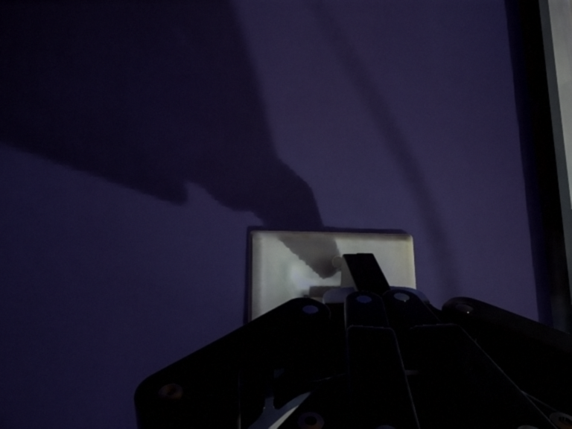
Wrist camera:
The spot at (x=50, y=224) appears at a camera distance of 16 centimetres.
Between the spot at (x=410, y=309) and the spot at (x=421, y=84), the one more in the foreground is the spot at (x=410, y=309).
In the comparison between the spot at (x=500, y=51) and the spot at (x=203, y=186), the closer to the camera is the spot at (x=203, y=186).
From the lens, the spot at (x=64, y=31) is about 18 centimetres away.
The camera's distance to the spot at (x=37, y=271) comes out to 16 centimetres.
